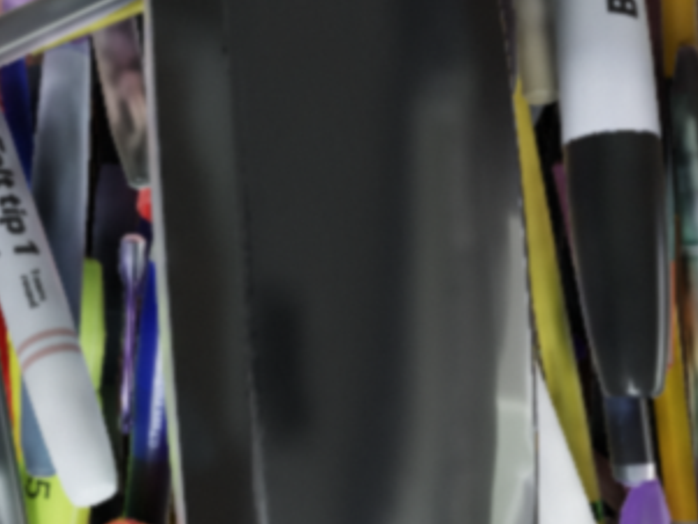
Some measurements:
If you measured straight from the black eyeglass case seen at <311, 239> to the stout marker seen at <601, 54> with a ruler, what would you get in cm? No need to be exact. Number only.
Answer:
8
From the camera's viewpoint, is the stout marker seen at <601, 54> closer in than point <267, 228>? Answer yes or no.
Answer:
no
What depth would a depth sensor at the camera report for the black eyeglass case seen at <311, 239> in cm? No need to be exact. Number only.
Answer:
16
depth check: point <613, 82> vs point <309, 112>, which is farther
Answer:
point <613, 82>
Compute the depth of point <38, 453> in camera coordinates. (Unit: cm) No need to be exact. Number only.
Answer:
18
Would point <650, 5> be more than 10 centimetres from the camera in this shot? Answer yes or no.
Answer:
yes
